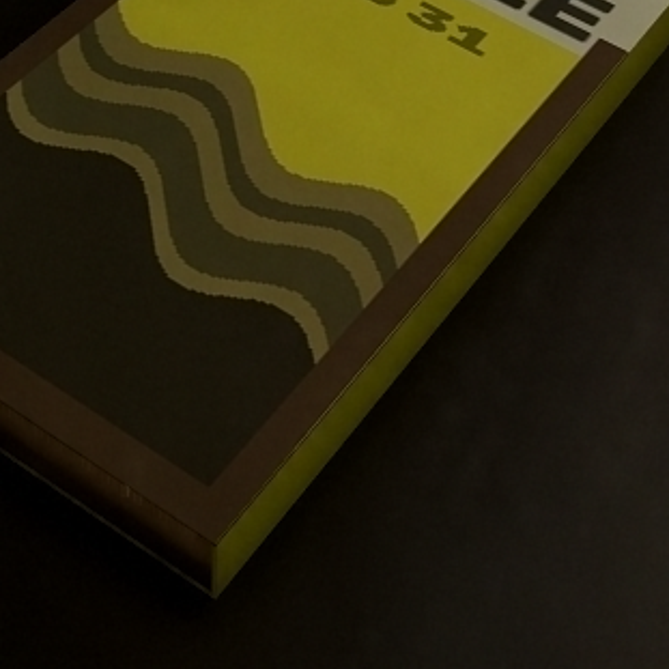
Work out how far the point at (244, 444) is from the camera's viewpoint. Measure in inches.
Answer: 8.3 inches
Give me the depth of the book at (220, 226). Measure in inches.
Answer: 9.3 inches
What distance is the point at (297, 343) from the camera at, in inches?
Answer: 8.8 inches
